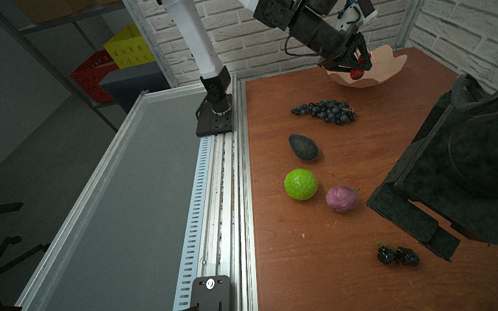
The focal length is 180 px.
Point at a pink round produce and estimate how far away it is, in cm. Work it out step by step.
Pixel: (342, 203)
Edges: (340, 211), (344, 185)
Apparent span = √((344 - 340)² + (211 - 185)²) = 26 px
Physical span ≈ 5.4 cm
Distance = focal length · physical span / apparent span = 180 · 5.4 / 26 = 37.4 cm
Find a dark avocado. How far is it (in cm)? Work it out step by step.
Pixel: (310, 149)
Edges: (291, 134), (315, 158)
Apparent span = √((315 - 291)² + (158 - 134)²) = 34 px
Physical span ≈ 8.8 cm
Distance = focal length · physical span / apparent span = 180 · 8.8 / 34 = 46.6 cm
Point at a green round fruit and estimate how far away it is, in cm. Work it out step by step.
Pixel: (307, 183)
Edges: (292, 170), (308, 198)
Apparent span = √((308 - 292)² + (198 - 170)²) = 32 px
Physical span ≈ 6.8 cm
Distance = focal length · physical span / apparent span = 180 · 6.8 / 32 = 38.2 cm
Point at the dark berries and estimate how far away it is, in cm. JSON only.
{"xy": [408, 257], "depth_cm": 30.4}
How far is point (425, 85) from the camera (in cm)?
59.3
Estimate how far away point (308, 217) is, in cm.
40.3
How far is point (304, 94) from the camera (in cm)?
68.0
